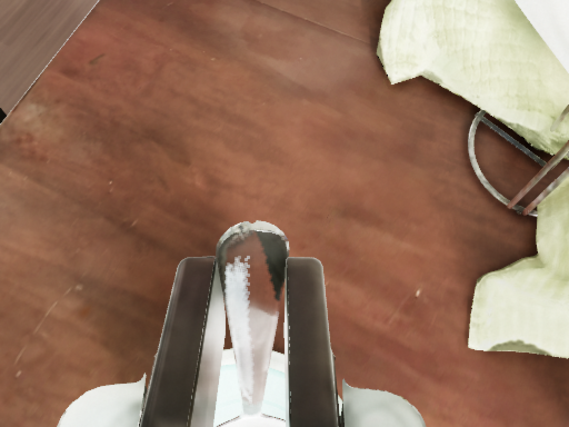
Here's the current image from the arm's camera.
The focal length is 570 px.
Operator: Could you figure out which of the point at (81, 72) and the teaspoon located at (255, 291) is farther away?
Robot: The point at (81, 72).
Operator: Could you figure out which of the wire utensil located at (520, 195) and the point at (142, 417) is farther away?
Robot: The wire utensil located at (520, 195).
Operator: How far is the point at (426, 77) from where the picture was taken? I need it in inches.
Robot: 18.5 in.
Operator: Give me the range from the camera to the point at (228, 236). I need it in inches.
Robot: 3.8 in.
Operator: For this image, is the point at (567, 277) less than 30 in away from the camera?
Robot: Yes.
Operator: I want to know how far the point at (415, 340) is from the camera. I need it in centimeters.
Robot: 39.5 cm.
